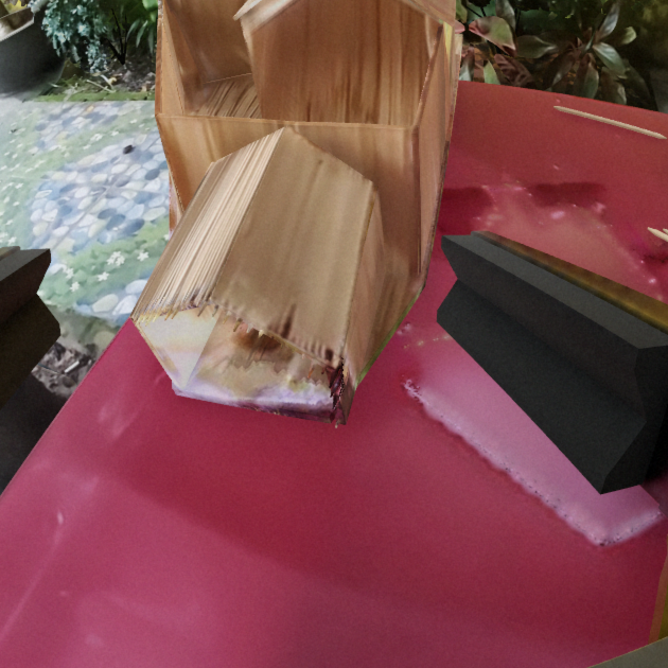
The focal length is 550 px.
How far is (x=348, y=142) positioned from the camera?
154 millimetres

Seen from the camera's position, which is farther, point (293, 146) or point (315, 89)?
point (315, 89)

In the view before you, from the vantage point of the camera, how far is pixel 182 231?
149 mm

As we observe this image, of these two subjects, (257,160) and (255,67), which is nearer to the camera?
(257,160)

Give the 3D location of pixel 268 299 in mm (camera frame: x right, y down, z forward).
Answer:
(-15, -8, 126)

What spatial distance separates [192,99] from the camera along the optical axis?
29.8 centimetres

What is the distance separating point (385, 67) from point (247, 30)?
64mm

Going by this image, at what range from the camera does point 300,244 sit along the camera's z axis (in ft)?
0.446

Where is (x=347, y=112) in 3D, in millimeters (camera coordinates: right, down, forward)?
(8, -102, 242)

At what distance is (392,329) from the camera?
17.7 cm

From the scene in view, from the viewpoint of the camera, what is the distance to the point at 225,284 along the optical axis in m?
0.121

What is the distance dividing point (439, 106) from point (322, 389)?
0.118 meters

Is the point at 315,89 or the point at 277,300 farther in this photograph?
the point at 315,89

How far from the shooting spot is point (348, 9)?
20.0 centimetres

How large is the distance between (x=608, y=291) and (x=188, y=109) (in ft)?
0.907

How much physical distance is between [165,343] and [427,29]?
0.161 m

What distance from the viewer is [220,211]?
14.1 centimetres
